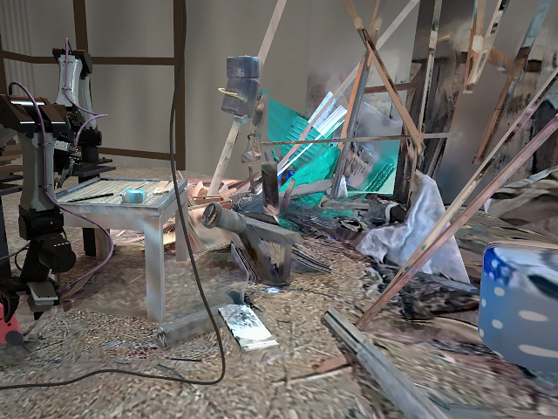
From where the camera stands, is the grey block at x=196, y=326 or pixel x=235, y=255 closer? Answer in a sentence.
The grey block at x=196, y=326 is closest.

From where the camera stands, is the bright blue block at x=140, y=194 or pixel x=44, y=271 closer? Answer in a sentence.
Pixel x=44, y=271 is closest.

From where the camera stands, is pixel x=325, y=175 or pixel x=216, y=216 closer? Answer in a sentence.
Pixel x=216, y=216 is closest.

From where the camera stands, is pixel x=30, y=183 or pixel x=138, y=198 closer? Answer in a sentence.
Pixel x=30, y=183 is closest.

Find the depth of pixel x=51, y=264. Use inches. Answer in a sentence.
It's about 32.7 in away.

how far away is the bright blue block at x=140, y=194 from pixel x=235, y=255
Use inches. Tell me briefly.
Looks like 18.1 in.

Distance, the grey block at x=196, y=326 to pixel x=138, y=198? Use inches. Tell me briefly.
Best guess: 15.3 in.

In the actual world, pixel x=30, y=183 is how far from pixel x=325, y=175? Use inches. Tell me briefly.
About 48.7 in.

